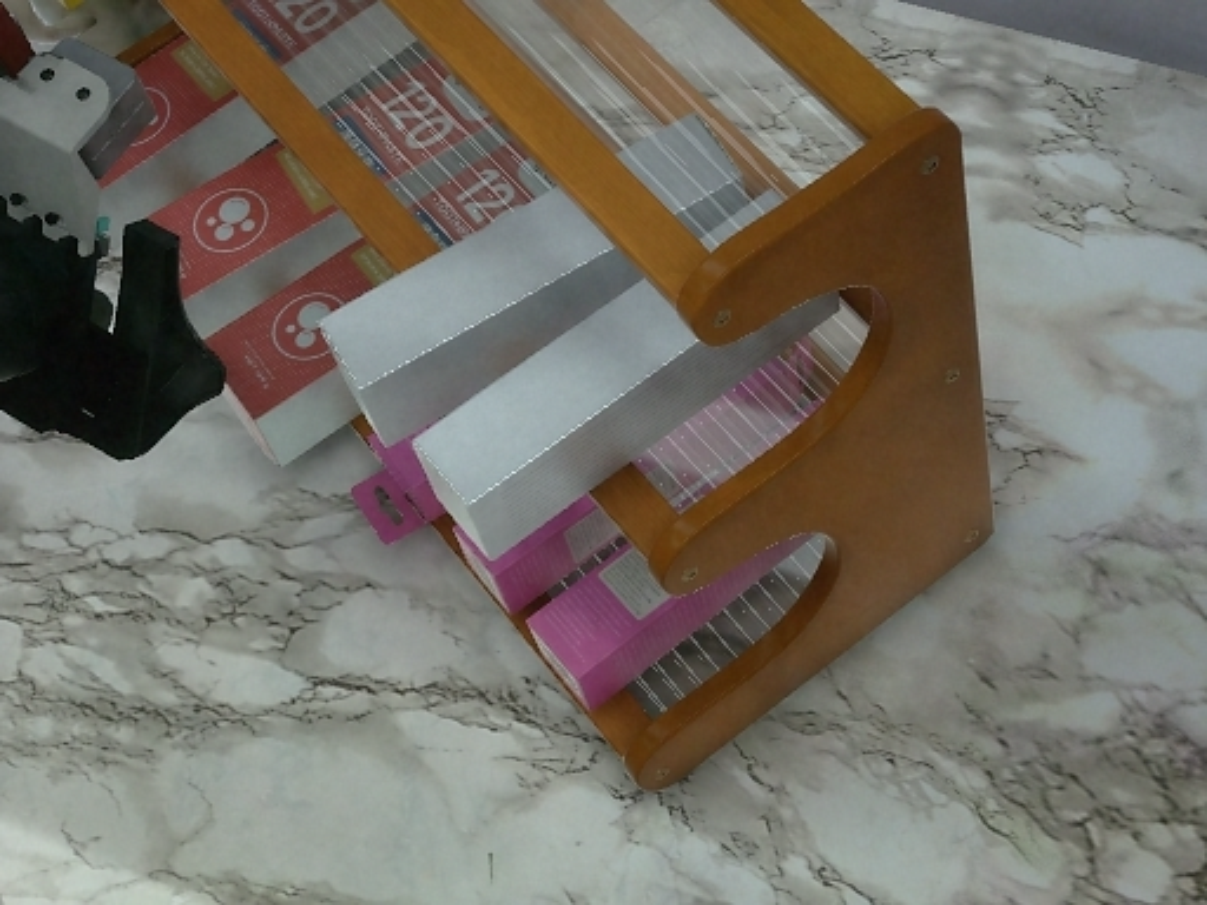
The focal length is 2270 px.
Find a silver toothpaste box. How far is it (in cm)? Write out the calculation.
Pixel: (496, 453)
Edges: (584, 320), (667, 435)
Apparent size = sqrt((667 - 584)**2 + (435 - 320)**2) = 142 px
True size ~ 5.5 cm
Depth = focal length * true size / apparent size = 2270 * 5.5 / 142 = 87.9 cm
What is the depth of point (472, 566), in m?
1.006
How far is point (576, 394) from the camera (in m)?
0.831
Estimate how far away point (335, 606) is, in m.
1.042
